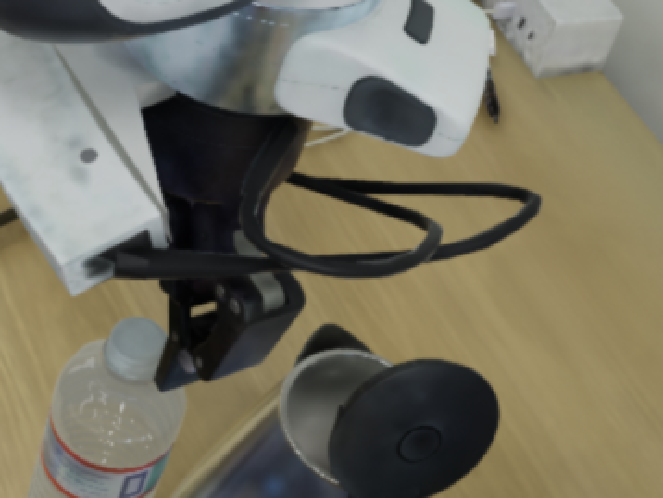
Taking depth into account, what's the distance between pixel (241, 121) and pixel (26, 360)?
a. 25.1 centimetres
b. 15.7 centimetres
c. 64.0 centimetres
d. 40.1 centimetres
d
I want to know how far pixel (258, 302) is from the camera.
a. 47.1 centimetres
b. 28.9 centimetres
a
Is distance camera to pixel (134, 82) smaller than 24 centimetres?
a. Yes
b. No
b
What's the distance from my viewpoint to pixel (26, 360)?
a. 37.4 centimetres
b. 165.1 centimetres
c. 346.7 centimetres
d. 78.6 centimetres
d
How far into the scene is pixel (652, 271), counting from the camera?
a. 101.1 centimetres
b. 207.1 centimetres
a
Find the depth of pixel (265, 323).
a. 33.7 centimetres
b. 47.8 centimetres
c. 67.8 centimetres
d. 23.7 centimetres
b
